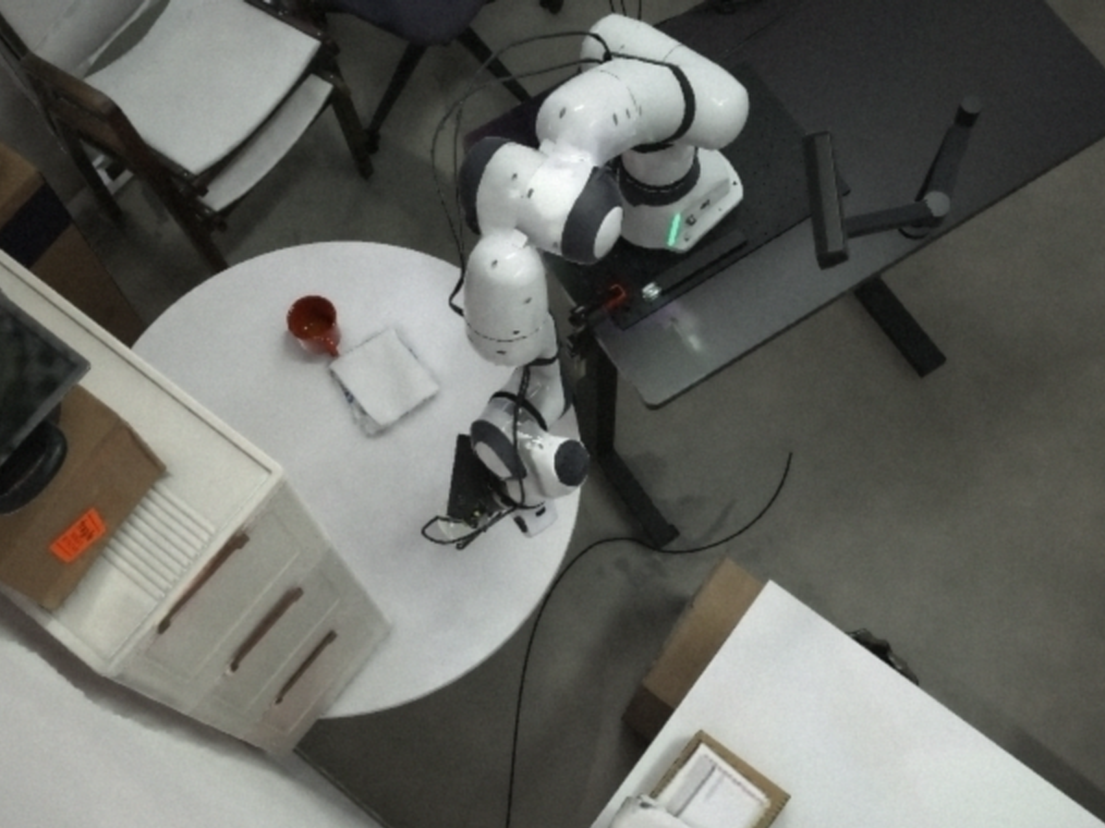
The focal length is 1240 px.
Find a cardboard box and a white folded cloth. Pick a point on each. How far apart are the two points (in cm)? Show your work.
Cardboard box: at (712, 804), depth: about 198.9 cm
White folded cloth: at (376, 389), depth: about 227.0 cm
Difference across the image: about 91.2 cm
Depth difference = 227.0 - 198.9 = 28.1 cm
Distance = sqrt(difference across the image^2 + depth difference^2) = sqrt(91.2^2 + 28.1^2) = 95.4 cm
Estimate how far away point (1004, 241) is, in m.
3.176
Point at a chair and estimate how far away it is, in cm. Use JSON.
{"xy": [193, 119], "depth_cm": 268.1}
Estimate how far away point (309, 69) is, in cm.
279.8
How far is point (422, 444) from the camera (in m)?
2.263
